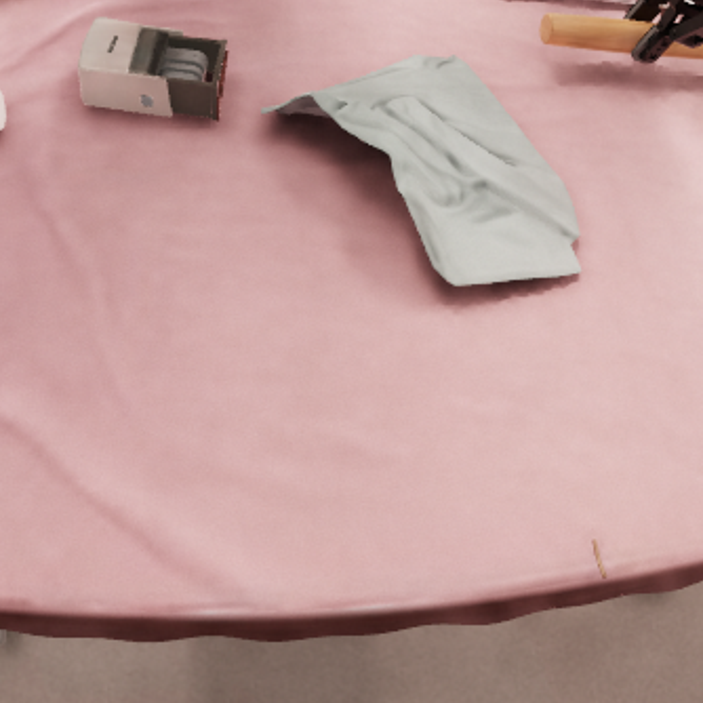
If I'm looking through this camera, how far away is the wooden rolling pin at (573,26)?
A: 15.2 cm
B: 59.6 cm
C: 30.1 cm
B
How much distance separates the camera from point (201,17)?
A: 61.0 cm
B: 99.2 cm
A
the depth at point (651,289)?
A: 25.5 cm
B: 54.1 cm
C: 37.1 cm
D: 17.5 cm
B
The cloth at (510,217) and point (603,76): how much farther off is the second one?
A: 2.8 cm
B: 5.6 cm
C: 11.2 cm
C
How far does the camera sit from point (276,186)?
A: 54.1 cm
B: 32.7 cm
A
